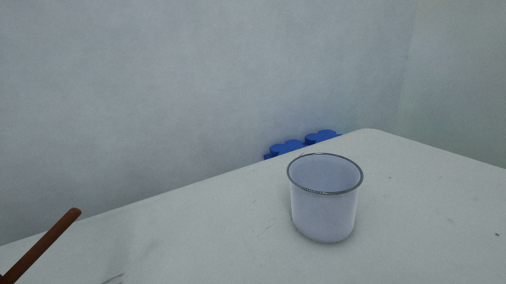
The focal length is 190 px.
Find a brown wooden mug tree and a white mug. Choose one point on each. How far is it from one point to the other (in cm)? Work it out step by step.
Brown wooden mug tree: at (22, 268), depth ≈ 13.9 cm
White mug: at (331, 221), depth ≈ 26.9 cm
Difference in the image plane ≈ 27.5 cm
Depth difference = 26.9 - 13.9 = 13.0 cm
Distance = sqrt(difference in the image plane^2 + depth difference^2) = sqrt(27.5^2 + 13.0^2) = 30.4 cm
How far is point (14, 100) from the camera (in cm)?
43.0
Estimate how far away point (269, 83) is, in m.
0.645
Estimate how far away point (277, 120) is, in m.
0.706
